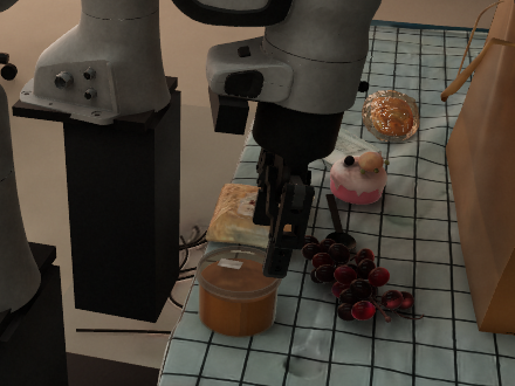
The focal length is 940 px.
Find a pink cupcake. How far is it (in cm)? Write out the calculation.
Location: (366, 176)
Endpoints: (330, 178), (387, 178)
Size in the image = 387 - 330 = 57 px
Actual size ≈ 6.8 cm
Distance = focal length * actual size / size in the image = 940 * 6.8 / 57 = 112.1 cm
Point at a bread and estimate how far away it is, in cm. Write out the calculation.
Location: (384, 107)
Endpoints: (362, 115), (420, 115)
Size in the image = 420 - 362 = 58 px
Actual size ≈ 7.6 cm
Distance = focal length * actual size / size in the image = 940 * 7.6 / 58 = 123.2 cm
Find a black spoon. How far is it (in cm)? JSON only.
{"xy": [345, 238], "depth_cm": 106.3}
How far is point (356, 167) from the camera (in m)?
1.123
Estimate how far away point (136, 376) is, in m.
1.717
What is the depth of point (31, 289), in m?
0.971
